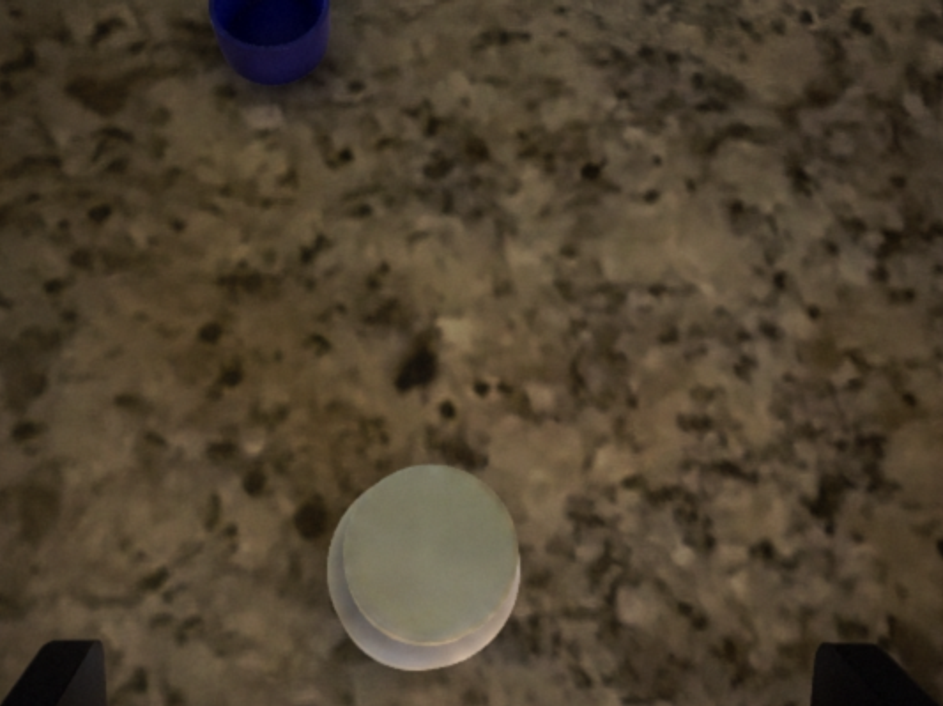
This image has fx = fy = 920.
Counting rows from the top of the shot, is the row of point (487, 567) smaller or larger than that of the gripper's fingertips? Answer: Smaller.
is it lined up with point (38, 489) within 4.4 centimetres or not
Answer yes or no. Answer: No.
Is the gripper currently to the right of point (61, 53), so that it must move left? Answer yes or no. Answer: Yes.
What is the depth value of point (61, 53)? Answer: Roughly 23.7 centimetres.
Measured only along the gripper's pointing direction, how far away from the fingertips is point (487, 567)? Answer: Roughly 1.2 centimetres.
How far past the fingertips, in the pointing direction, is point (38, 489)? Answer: Roughly 7.4 centimetres.
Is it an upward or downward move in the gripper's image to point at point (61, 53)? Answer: Up.
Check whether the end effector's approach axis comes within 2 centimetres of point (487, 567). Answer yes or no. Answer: Yes.
